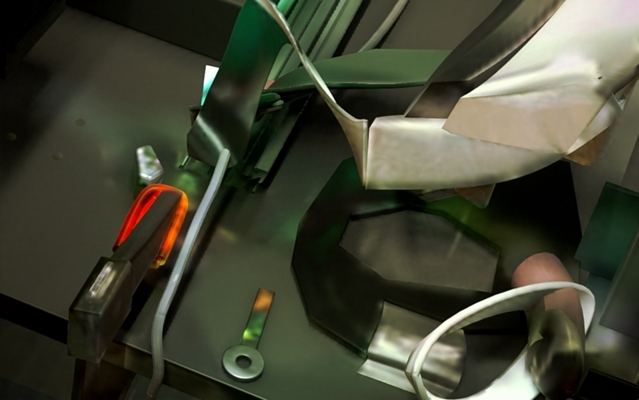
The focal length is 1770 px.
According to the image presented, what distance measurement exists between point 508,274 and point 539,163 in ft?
0.402

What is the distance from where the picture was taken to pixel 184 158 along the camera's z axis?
872mm

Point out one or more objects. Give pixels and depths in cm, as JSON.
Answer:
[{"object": "white ring", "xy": [552, 368], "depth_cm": 78.5}, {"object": "white curved shell", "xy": [555, 52], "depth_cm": 72.4}]

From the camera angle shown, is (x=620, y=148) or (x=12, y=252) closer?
(x=12, y=252)

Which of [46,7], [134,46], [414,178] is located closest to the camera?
[414,178]

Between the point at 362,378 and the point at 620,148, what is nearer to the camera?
the point at 362,378

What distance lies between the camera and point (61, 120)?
2.882ft

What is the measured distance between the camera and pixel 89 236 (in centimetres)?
82.9

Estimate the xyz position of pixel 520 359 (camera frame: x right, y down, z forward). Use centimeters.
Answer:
(9.3, 7.3, 81.4)

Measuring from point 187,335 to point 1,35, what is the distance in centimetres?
16.8

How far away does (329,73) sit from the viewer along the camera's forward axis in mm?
889

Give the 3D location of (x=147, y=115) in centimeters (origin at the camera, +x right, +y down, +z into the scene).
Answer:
(-8.7, -4.3, 89.2)

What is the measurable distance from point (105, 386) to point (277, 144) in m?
0.147

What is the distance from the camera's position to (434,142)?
0.762m

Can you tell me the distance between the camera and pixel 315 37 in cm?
92.9

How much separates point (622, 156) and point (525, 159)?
20.3 centimetres

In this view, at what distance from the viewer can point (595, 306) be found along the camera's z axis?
0.857 meters

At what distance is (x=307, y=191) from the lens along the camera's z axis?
87.5 cm
